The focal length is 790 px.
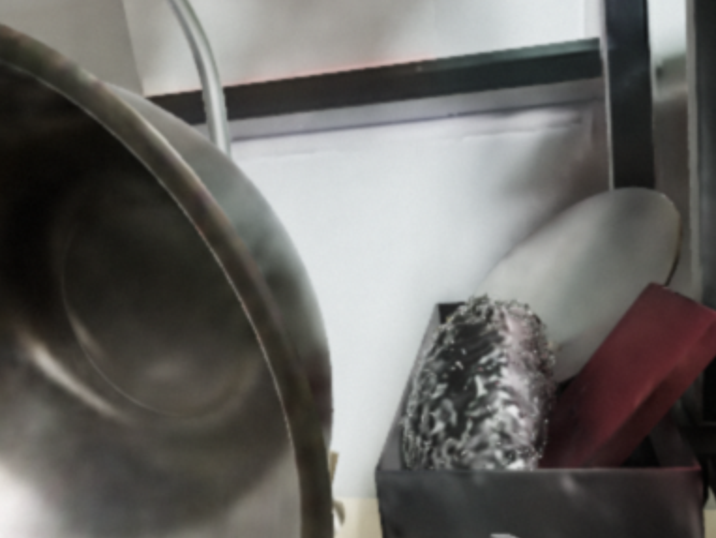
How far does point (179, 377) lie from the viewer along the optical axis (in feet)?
0.66

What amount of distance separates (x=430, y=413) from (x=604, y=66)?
0.23 metres

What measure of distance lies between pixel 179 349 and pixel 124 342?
1.8 centimetres

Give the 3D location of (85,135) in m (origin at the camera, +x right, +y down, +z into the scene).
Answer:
(-0.066, -0.032, 0.185)

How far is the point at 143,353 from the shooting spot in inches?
7.95

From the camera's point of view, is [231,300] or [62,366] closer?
[231,300]

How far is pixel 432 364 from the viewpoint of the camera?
0.30 meters

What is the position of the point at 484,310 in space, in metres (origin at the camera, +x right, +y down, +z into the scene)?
(0.048, 0.016, 0.314)

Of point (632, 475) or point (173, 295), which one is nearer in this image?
point (173, 295)

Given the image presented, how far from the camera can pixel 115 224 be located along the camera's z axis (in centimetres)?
19.2

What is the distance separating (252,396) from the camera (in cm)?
19.4

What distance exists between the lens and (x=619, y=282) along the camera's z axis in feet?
1.13

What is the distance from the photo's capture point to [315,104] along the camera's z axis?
0.44 meters

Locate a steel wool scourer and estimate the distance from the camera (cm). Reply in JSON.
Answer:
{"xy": [465, 407], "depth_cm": 27.5}

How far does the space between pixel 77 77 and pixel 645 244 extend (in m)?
0.28

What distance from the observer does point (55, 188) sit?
19.8cm

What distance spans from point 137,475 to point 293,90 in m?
0.27

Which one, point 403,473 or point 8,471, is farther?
point 403,473
